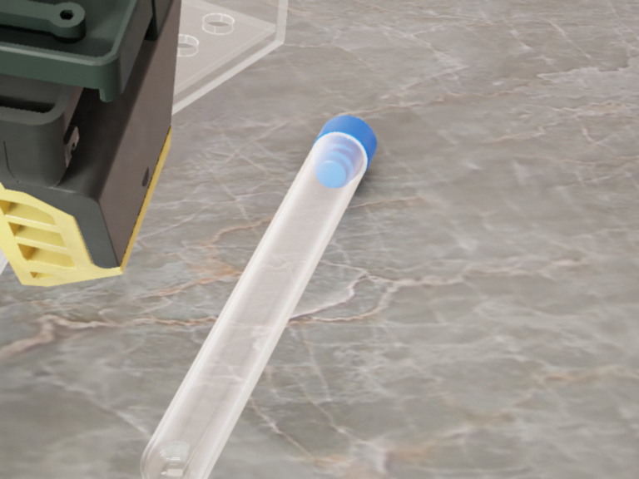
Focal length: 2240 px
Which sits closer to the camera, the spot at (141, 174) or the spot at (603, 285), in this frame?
the spot at (141, 174)
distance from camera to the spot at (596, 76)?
around 64.5 cm
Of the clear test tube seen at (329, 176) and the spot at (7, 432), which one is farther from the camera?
the clear test tube seen at (329, 176)
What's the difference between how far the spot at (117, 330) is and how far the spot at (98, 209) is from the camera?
around 10.0 cm
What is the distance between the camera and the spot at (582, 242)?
around 56.0 cm
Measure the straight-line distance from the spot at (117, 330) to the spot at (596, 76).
around 19.9 cm
